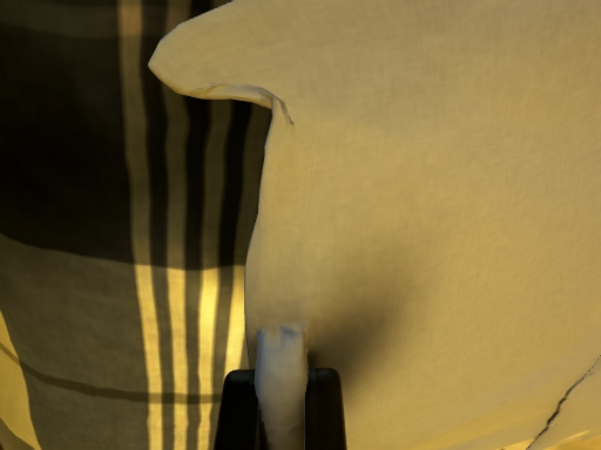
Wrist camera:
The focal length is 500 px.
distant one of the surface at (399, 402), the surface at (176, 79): The surface at (399, 402)
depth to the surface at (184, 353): 0.204 meters
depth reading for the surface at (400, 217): 0.087 meters
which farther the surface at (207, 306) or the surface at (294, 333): The surface at (207, 306)
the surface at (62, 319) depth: 0.189 meters
